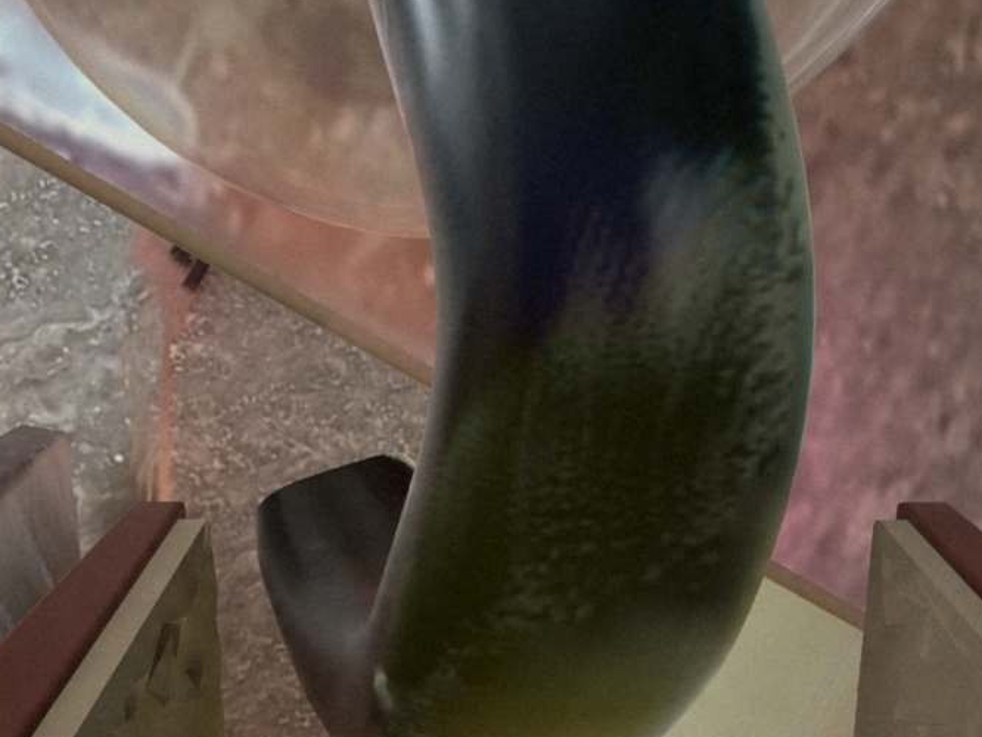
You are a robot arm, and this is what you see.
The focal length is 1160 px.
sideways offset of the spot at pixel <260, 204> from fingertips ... 40 millimetres to the left
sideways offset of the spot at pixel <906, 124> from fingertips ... 70 millimetres to the right
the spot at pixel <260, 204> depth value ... 187 millimetres
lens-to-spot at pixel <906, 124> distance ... 205 millimetres
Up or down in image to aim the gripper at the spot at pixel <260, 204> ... up
